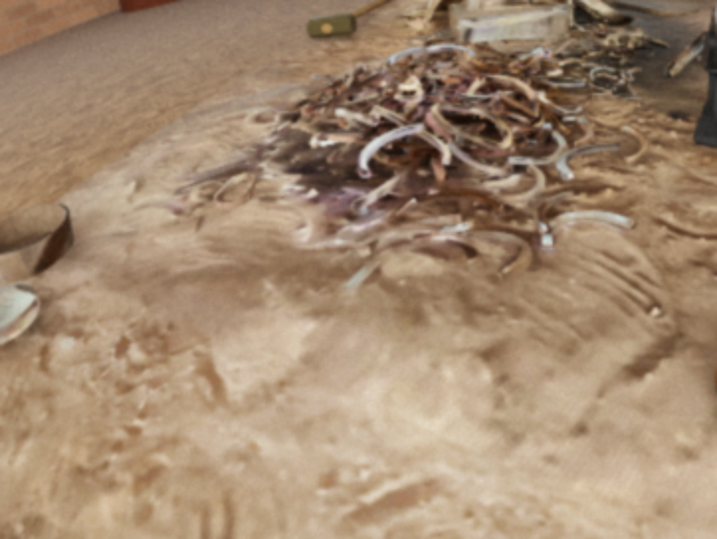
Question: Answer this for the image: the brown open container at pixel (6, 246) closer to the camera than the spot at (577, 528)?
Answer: No.

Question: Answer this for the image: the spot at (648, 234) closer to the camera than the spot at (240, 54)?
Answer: Yes.

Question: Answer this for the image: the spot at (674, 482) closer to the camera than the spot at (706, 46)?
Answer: Yes.

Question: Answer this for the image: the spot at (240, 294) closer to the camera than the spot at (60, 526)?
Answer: No.

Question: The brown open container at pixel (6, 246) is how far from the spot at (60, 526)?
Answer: Roughly 16.2 inches in a straight line.

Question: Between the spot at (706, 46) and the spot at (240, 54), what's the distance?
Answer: That's roughly 45.1 inches.

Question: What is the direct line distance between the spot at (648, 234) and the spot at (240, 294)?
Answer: Around 14.6 inches, point to point.

